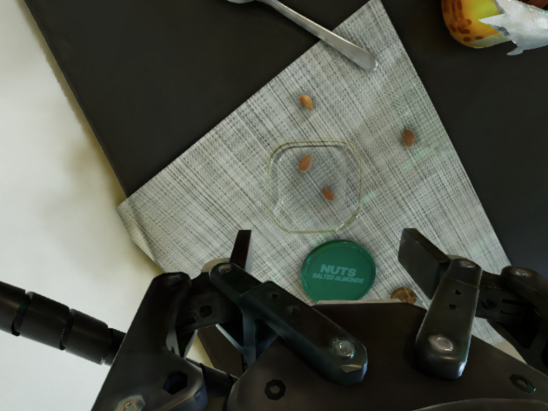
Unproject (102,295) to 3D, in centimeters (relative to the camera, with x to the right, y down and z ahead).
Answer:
(-14.7, 7.8, 24.6)

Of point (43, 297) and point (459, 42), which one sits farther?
point (459, 42)

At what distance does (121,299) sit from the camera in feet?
0.876

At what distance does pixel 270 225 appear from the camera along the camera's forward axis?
304 mm

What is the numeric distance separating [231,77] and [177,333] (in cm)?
22.3

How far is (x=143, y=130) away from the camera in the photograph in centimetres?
27.4

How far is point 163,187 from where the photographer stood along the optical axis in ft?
0.928

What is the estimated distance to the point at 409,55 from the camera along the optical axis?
24.8 centimetres

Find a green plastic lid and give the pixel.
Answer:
(351, 270)

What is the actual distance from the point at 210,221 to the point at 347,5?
0.775 ft

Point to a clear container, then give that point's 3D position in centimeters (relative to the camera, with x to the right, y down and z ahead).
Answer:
(289, 201), at (1.7, -0.4, 29.2)

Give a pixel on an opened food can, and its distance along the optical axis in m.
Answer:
(480,4), 0.195 m

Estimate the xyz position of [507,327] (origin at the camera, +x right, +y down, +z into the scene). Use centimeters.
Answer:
(9.5, 5.0, 10.7)

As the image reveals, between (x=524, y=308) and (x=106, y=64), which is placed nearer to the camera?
(x=524, y=308)

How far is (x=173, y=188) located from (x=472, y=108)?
0.996 ft

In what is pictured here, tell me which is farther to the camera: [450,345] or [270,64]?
[270,64]

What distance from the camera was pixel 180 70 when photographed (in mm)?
256

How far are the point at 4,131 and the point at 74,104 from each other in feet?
0.285

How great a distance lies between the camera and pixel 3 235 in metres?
0.184

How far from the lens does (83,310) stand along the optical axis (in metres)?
0.224
